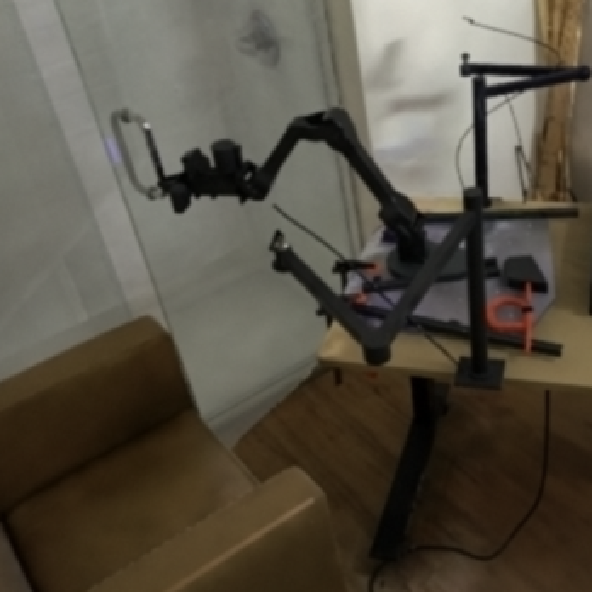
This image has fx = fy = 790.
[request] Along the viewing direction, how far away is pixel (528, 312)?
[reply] It's 1.64 m away.
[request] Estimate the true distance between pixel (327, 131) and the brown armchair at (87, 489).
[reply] ~0.98 m
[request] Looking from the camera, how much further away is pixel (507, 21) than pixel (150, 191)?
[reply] By about 0.42 m.
